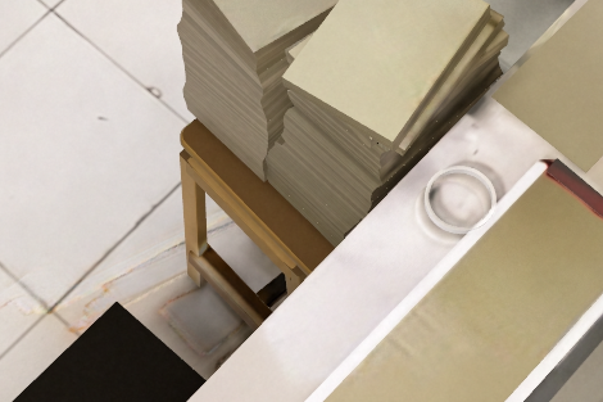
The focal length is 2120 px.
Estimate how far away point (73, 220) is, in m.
3.501
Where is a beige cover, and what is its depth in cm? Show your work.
Location: (485, 355)
Endpoints: (429, 272), (541, 380)
Span in pixels = sqrt((541 - 429)^2 + (380 - 272)^2) = 156 px
Physical span ≈ 18.9 cm
Distance = focal length * physical span / span in pixels = 2120 * 18.9 / 156 = 256.8 cm
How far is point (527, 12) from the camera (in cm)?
344.1
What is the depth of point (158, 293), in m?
3.443
